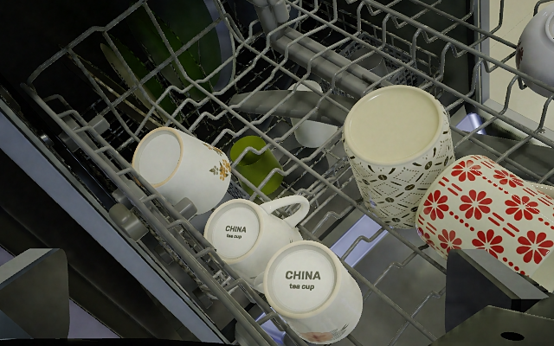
The estimated depth of the cream diamond mug at pixel (401, 150) from the camera is 43.8 cm.
The 3D distance between the cream diamond mug at pixel (401, 150) and the point at (363, 292) comes to 45.5 cm.
Measured from the camera, the point at (350, 262) is 88.1 cm away.
Between the point at (166, 182) and the point at (42, 317), the distance is 39.2 cm.
The point at (211, 189) and the point at (188, 177) sit about 3.2 cm from each other.
